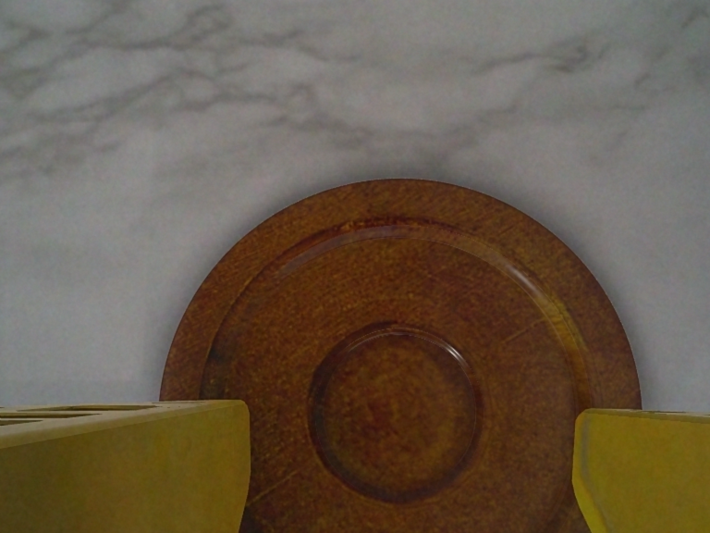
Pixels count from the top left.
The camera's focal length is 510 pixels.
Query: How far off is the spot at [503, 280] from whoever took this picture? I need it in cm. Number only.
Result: 12.0
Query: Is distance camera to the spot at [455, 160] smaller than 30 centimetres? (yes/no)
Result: Yes.
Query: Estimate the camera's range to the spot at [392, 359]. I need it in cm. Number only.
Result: 12.0
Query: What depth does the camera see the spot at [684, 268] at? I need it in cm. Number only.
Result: 12.9
